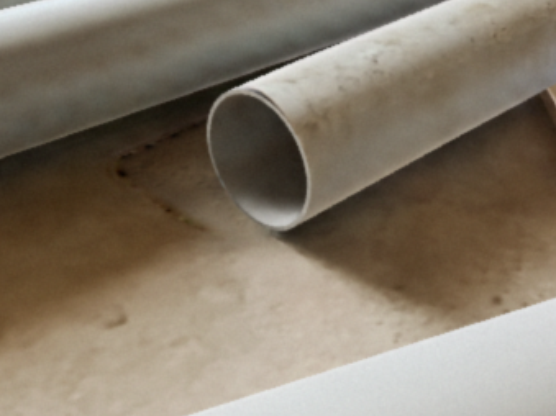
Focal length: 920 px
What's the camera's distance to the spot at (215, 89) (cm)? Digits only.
57.4
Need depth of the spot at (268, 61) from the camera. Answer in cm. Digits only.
57.1
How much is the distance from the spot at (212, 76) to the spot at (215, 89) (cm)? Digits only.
3.3
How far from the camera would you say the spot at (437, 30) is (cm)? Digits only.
50.6
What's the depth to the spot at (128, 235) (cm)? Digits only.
46.1
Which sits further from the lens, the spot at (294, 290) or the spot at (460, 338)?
spot at (294, 290)
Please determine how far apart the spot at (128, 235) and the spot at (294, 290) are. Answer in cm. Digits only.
8.8
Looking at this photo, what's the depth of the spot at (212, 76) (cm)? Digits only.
54.1
